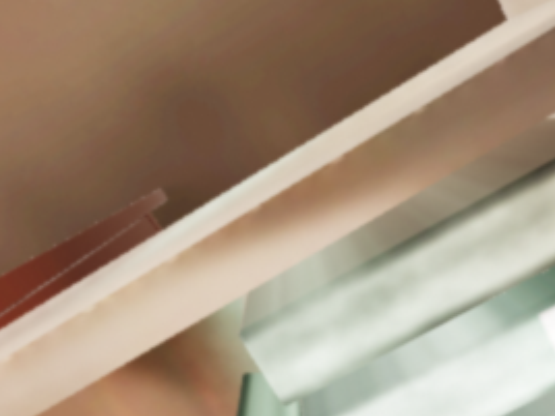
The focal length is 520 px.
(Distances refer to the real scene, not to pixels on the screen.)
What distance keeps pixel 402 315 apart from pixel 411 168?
1.36 inches

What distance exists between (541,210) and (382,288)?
0.035 metres

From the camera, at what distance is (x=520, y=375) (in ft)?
0.354

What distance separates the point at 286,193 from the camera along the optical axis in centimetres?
8.8

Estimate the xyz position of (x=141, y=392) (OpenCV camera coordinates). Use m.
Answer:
(-0.044, 0.060, 0.167)

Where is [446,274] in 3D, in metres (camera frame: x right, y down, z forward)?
(0.034, 0.014, 0.104)

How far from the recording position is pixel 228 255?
0.294 feet

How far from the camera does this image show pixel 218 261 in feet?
0.295

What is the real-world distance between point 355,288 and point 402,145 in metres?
0.033

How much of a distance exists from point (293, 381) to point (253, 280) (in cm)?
3.1

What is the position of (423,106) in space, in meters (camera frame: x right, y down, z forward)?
(0.024, -0.016, 0.086)

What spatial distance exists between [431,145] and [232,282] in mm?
41

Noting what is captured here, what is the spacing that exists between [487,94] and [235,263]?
0.050 metres

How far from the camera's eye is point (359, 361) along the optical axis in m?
0.108

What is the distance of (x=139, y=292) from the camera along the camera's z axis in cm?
9.1

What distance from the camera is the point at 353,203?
8.8 centimetres

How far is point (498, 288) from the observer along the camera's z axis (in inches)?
4.12

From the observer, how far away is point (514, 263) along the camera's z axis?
104 mm
